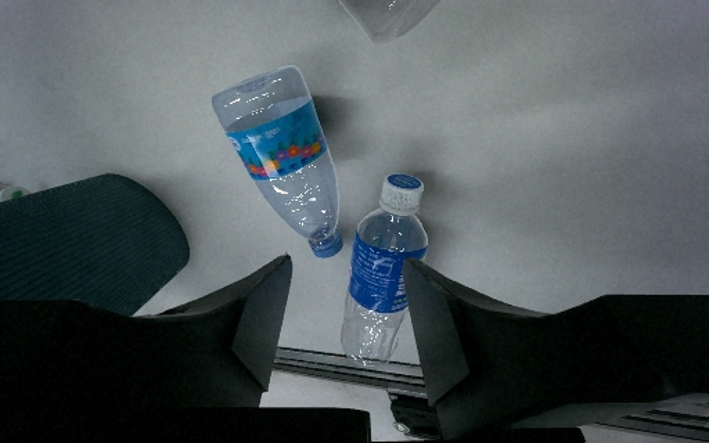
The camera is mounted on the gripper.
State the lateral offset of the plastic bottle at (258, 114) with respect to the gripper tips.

left by 6 cm

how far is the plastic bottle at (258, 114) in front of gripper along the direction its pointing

8 cm

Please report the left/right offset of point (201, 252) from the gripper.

left by 21 cm

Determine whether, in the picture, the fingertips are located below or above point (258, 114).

below

